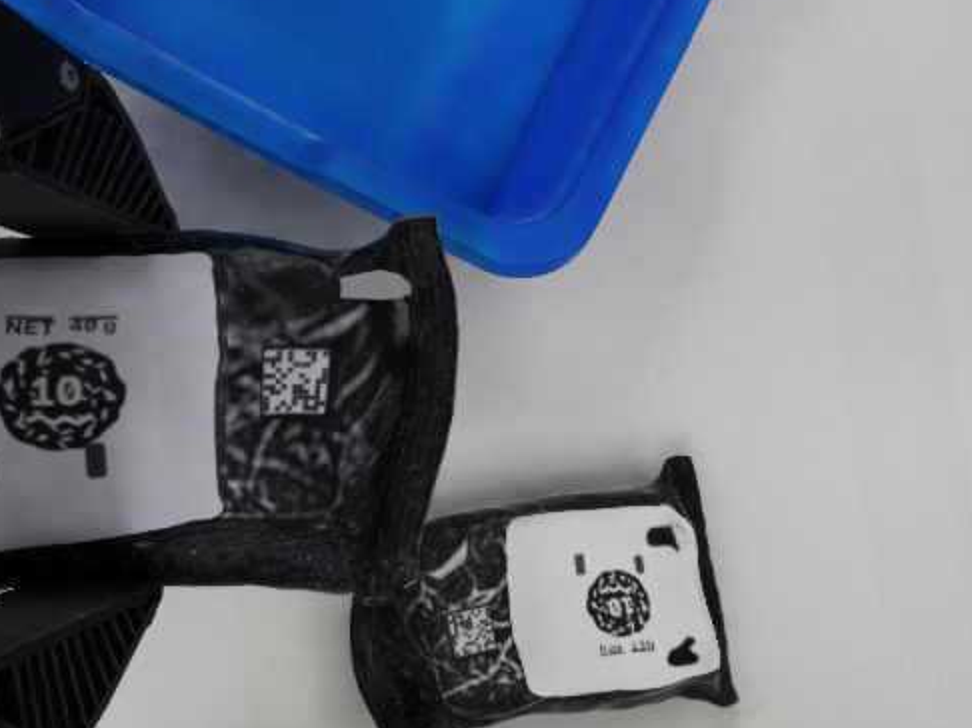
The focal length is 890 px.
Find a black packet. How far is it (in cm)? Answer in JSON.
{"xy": [143, 359], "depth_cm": 16.2}
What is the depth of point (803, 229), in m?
0.359
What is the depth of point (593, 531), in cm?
28.9
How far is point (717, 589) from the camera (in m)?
0.315
